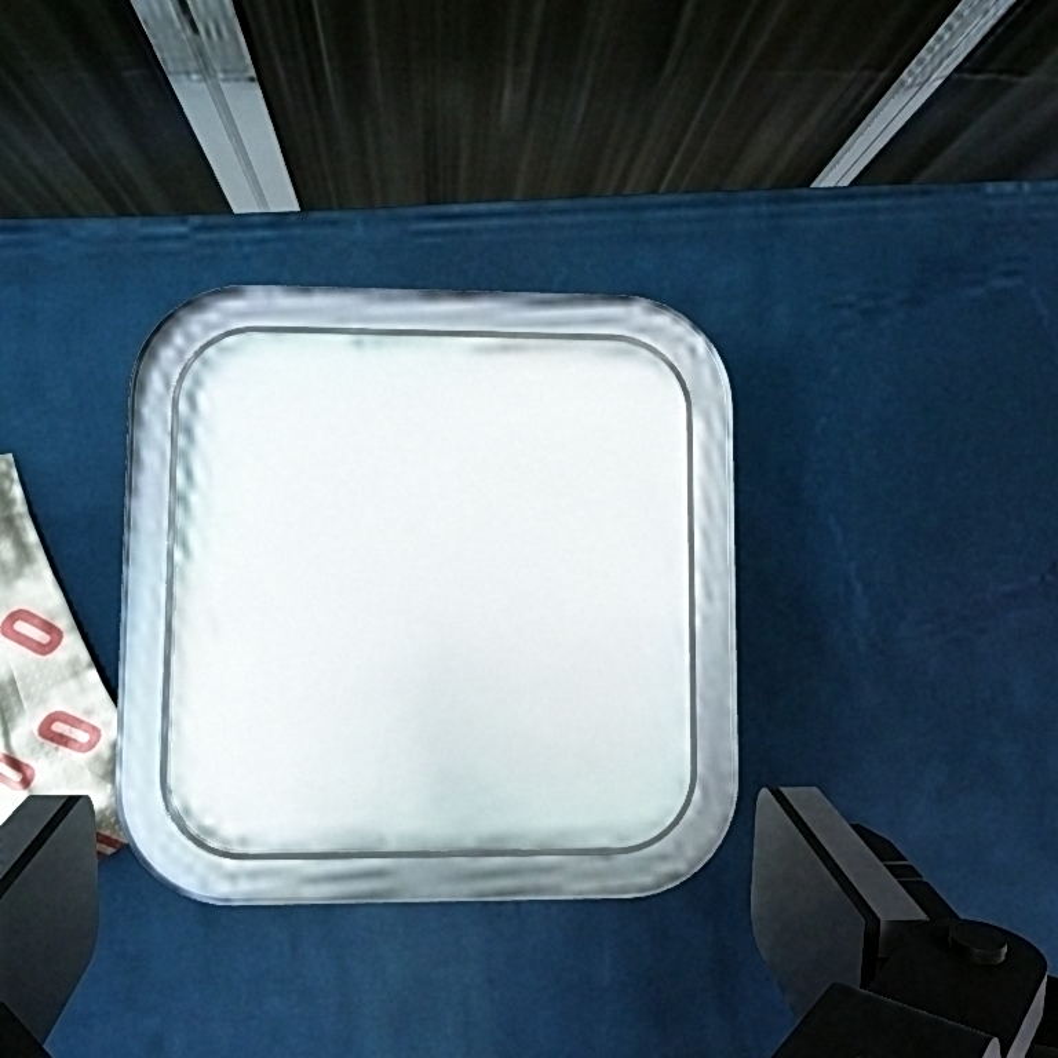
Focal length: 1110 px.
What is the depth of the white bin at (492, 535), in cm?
24.9
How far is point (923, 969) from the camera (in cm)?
9.9
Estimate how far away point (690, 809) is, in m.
0.250
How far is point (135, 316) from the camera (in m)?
0.419
